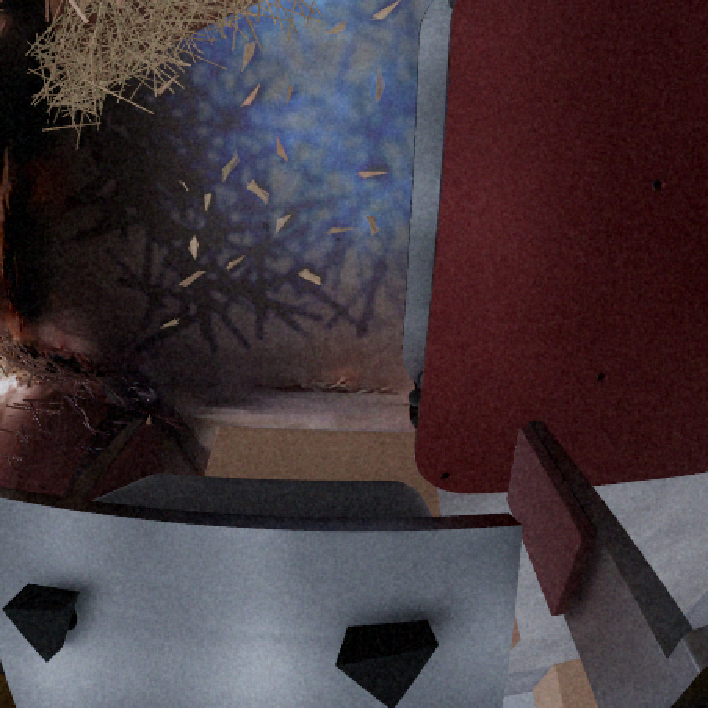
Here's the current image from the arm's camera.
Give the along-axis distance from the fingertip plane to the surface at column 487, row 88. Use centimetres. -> 23 centimetres.
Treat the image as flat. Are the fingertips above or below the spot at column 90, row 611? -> Above.
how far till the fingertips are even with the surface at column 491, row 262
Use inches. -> 10 inches.
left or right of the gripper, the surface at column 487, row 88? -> Right.
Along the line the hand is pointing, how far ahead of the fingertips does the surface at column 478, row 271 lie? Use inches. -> 10 inches.
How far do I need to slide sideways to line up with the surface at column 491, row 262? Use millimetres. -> Right: 108 millimetres.
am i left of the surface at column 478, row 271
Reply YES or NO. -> YES.
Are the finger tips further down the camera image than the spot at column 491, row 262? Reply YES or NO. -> YES.
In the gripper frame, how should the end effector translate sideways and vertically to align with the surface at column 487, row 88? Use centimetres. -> Right: 9 centimetres, up: 14 centimetres.
